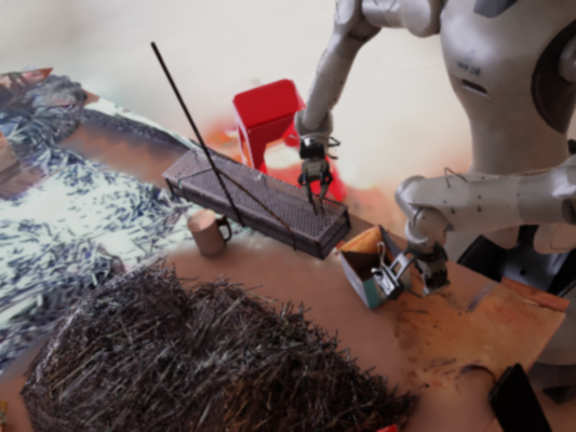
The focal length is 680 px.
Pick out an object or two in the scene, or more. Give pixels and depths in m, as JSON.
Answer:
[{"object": "long grey perforated panel", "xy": [269, 218], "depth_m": 1.857}]

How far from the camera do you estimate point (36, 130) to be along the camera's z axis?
2476mm

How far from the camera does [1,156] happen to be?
235.8 cm

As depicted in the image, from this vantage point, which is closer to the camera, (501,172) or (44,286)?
(501,172)

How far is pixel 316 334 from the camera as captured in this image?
61.27 inches

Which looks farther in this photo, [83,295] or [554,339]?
[83,295]

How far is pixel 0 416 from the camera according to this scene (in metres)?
1.615

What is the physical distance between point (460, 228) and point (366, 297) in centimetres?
46.9

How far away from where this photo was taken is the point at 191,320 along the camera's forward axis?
5.380 feet

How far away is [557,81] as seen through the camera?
1309mm

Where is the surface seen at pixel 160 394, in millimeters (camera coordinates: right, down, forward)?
(-280, 393, 1500)

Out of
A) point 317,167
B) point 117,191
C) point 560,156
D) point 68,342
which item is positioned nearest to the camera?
point 560,156

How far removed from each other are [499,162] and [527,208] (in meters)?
0.428

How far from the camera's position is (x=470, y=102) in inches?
57.84

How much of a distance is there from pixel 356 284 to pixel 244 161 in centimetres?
123.8

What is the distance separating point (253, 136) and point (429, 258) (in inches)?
50.07

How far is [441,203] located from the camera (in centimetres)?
118.9

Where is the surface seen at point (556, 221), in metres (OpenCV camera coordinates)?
(0.441, 0.010, 1.106)
